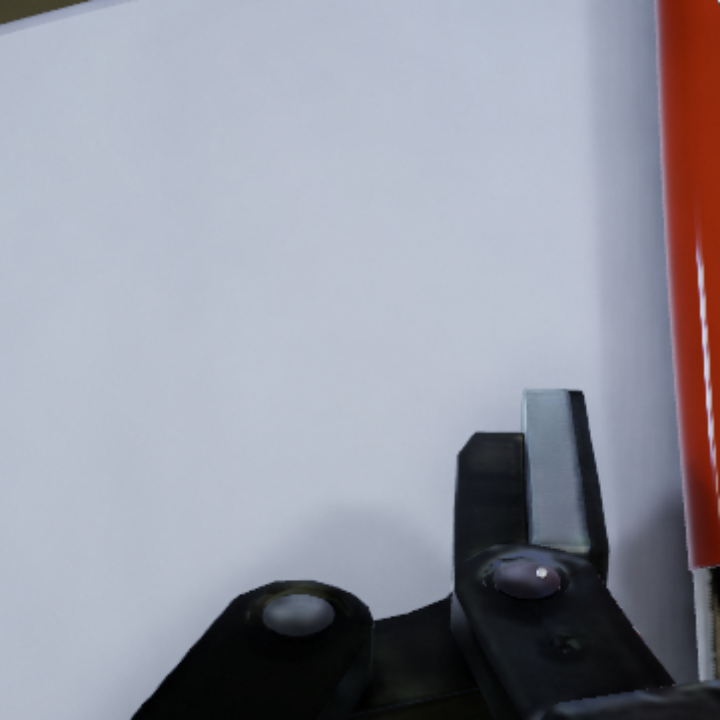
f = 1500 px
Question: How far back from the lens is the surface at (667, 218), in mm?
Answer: 182mm

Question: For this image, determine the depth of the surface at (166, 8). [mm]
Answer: 201mm

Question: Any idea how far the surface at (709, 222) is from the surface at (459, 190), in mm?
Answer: 33mm

